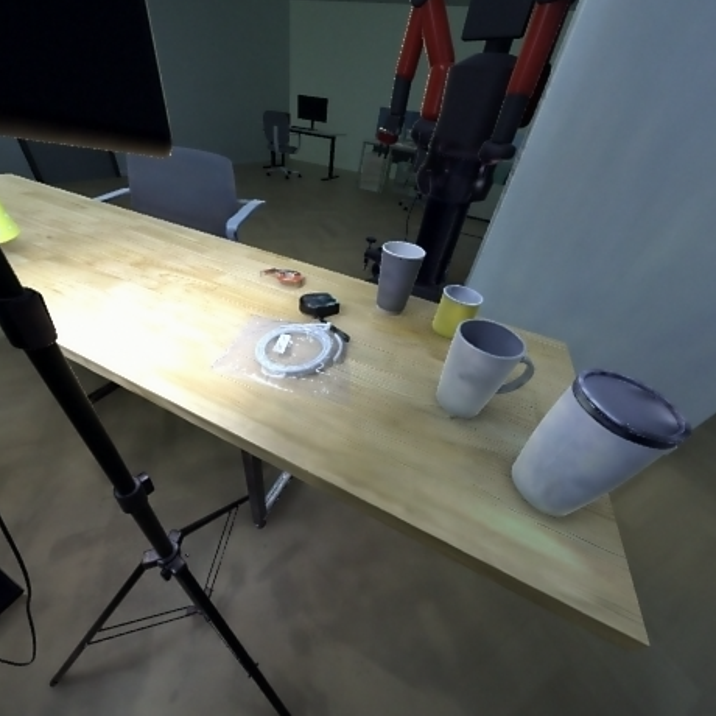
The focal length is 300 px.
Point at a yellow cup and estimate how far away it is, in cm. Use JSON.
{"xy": [461, 304], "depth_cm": 54.2}
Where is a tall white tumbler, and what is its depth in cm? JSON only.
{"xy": [576, 435], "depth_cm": 27.7}
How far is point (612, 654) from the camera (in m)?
0.778
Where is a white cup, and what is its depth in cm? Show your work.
Pixel: (486, 346)
Endpoints: (472, 417), (503, 325)
Apparent size = sqrt((503 - 472)**2 + (417 - 325)**2) = 97 px
Physical size ~ 13.8 cm
Depth = focal length * physical size / apparent size = 300 * 13.8 / 97 = 42.7 cm
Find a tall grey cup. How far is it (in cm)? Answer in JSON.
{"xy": [396, 268], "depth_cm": 56.6}
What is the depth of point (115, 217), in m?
0.920
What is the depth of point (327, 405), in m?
0.427
